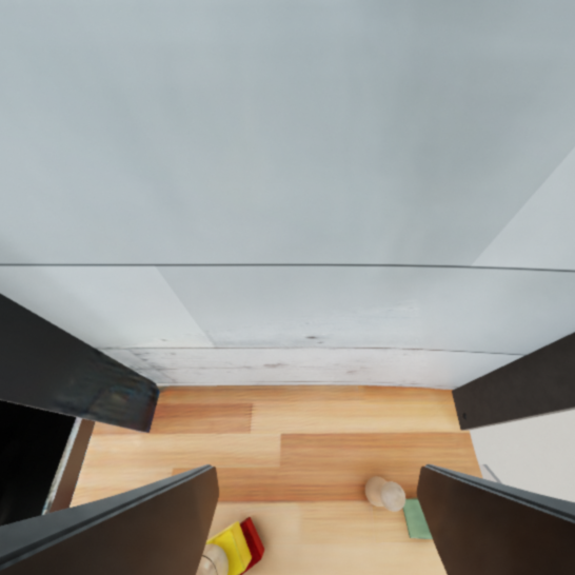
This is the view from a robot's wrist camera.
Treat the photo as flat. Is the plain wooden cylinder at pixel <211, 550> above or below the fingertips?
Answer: Below
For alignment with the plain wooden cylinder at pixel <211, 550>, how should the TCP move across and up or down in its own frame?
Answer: 2.7in left and 6.1in down
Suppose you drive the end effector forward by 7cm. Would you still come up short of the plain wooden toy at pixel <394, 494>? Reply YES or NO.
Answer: YES
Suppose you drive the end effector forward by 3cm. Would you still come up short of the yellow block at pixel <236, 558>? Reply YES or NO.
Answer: YES
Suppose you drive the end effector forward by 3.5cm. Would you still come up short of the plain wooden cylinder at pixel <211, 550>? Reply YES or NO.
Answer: YES
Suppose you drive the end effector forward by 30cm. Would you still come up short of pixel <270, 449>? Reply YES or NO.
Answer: NO
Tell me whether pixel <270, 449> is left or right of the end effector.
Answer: Left
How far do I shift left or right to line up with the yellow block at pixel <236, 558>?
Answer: 2.1in left
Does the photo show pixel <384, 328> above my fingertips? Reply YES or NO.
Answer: YES
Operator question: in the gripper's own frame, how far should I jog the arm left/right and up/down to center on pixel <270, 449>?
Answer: 1.5in left and 6.6in down
